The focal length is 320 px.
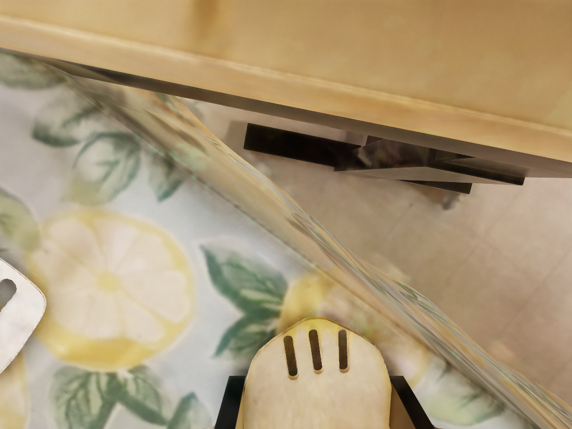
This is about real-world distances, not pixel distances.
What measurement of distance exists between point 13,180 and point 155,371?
10.2 cm

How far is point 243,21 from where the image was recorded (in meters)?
0.07

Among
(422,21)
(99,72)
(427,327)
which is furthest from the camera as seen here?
(427,327)

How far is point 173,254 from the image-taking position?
139mm

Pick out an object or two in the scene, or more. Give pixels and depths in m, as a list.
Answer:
- wooden utensil [268,398]: 0.134 m

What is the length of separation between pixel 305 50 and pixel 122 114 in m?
0.11

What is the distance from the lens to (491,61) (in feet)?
0.23

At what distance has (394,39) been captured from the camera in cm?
6.9

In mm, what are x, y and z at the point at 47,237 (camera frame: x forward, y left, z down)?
(137, 103, 10)

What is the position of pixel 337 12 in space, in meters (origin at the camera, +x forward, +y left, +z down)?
(0.068, -0.011, -0.043)

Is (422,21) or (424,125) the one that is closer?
(422,21)

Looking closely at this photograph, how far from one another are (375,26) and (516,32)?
0.03m

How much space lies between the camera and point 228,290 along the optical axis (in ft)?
0.47

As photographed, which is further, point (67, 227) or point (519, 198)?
point (519, 198)

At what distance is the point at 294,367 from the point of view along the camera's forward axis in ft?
0.48

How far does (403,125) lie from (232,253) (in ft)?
0.28

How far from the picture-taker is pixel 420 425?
0.11m

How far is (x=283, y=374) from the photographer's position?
0.13m
